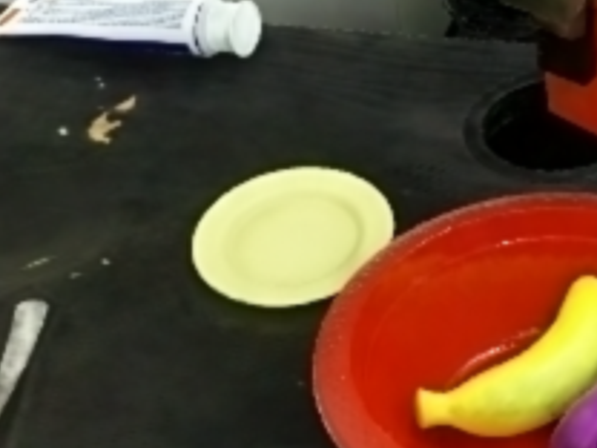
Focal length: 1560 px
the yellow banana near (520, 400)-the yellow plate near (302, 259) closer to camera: the yellow banana
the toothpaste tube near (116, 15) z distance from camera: 882 mm
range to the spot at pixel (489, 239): 667 mm
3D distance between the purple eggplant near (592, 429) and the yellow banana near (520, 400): 40 mm
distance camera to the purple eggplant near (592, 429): 587 mm
